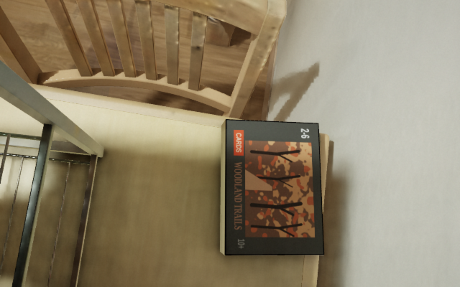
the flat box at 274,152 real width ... 0.148 metres
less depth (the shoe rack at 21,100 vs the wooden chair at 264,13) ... the shoe rack
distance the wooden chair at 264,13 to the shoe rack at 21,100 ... 0.374 metres
